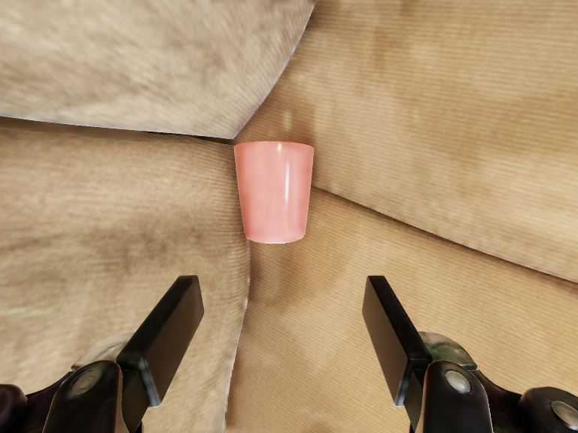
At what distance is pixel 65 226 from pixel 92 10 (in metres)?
0.100

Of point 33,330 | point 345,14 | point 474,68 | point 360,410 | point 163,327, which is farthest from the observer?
point 360,410

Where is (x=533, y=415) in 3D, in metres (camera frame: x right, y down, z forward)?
(0.051, 0.041, 0.046)

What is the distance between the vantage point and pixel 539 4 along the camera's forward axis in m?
0.133

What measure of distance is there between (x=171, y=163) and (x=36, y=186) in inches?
2.86

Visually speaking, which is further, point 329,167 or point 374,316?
point 329,167

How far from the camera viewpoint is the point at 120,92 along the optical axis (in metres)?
0.119

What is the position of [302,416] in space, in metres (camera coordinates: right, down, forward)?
(0.014, 0.193, 0.221)

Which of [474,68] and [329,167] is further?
[329,167]

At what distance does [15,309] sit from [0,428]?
0.092 metres

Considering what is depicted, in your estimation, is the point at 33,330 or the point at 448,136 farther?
the point at 448,136

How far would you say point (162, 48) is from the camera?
111 millimetres

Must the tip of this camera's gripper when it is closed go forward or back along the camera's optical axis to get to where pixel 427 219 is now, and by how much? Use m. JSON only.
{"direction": "forward", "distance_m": 0.067}

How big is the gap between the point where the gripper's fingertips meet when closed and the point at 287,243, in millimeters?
126

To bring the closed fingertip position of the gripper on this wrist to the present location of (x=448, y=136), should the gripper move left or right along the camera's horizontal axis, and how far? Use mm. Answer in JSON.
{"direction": "right", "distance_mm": 116}

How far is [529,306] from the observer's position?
0.528 feet

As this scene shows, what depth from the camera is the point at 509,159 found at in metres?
0.146

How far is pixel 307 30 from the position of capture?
0.621 feet

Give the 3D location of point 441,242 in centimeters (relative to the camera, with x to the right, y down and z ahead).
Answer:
(12.4, 2.1, 18.1)

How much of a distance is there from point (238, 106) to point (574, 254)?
0.250 meters

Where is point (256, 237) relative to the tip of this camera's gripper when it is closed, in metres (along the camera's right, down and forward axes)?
(-0.024, -0.013, 0.086)

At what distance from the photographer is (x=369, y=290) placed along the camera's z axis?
0.091m

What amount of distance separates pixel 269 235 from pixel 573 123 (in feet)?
0.679

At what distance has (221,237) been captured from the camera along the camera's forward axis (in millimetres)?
190

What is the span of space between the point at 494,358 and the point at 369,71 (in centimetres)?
23.8

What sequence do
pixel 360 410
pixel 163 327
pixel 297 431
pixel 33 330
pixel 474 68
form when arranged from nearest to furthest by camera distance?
1. pixel 163 327
2. pixel 33 330
3. pixel 474 68
4. pixel 360 410
5. pixel 297 431

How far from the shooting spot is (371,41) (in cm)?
17.2
